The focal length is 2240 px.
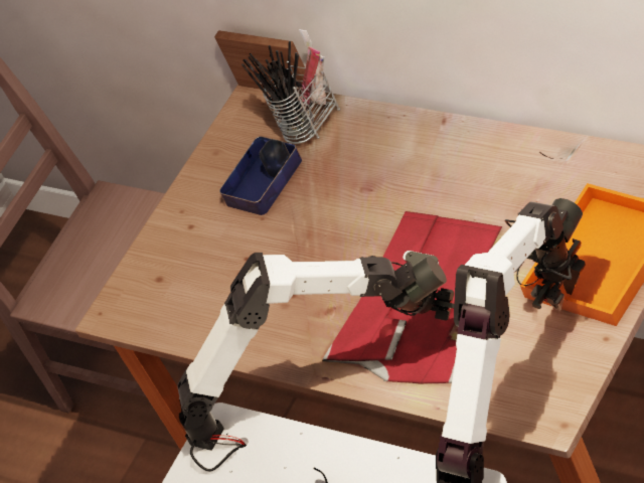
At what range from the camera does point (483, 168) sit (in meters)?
4.69

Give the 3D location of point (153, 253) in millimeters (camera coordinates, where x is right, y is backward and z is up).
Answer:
(-364, -4838, -25)

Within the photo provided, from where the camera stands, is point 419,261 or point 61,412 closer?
point 419,261

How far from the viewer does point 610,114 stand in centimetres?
459.9

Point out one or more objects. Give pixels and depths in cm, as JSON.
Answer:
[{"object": "black chopsticks", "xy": [284, 88], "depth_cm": 477.6}, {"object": "dark blue box", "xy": [244, 189], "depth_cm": 486.9}, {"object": "silver wire utensil holder", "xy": [310, 116], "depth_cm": 489.0}, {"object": "chair", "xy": [75, 278], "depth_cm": 530.0}]

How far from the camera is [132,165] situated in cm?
572.1

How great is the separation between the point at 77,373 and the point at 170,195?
696 millimetres

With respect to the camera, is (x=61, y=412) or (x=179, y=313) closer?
(x=179, y=313)

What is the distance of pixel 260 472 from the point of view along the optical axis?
433.9 centimetres

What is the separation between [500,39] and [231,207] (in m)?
0.71

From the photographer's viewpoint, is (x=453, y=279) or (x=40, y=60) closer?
(x=453, y=279)

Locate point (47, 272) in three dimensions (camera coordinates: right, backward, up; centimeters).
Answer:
(-65.4, -534.4, -7.3)

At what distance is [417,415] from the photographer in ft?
14.21

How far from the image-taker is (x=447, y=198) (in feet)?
15.30

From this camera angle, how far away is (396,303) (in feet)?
13.93

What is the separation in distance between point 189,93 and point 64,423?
3.047 feet

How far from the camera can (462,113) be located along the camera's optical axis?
15.893 ft

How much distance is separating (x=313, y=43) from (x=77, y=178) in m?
0.85
